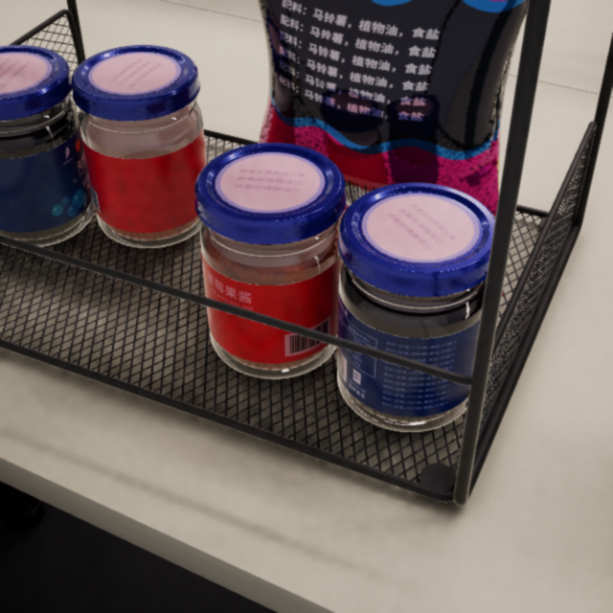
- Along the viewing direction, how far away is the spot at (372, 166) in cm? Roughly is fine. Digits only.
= 39
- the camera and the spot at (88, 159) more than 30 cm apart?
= yes
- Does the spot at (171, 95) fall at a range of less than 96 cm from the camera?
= yes
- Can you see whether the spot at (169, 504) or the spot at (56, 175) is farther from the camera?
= spot at (56, 175)
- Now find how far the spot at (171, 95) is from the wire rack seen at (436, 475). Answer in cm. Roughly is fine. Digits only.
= 20
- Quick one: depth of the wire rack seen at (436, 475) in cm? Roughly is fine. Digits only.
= 35
